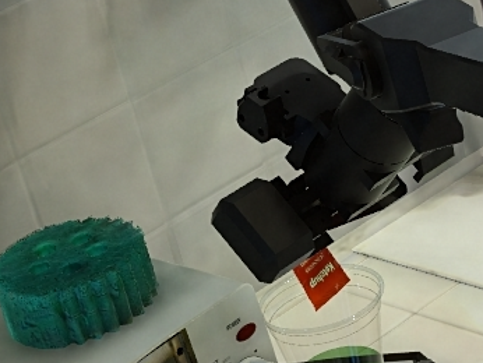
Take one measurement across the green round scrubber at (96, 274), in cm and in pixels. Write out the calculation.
Actual span ≈ 9.8 cm
Edge pixels: (0, 304), (150, 258)
Span in pixels = sqrt((150 - 0)^2 + (304 - 258)^2) = 157 px
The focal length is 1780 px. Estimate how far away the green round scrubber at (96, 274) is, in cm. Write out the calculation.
Distance = focal length * actual span / span in pixels = 1780 * 9.8 / 157 = 111.1 cm
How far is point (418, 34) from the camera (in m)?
1.018
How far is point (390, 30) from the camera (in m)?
1.031
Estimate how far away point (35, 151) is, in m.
1.350
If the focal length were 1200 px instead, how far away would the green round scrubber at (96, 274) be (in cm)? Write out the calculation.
Distance = focal length * actual span / span in pixels = 1200 * 9.8 / 157 = 74.9 cm
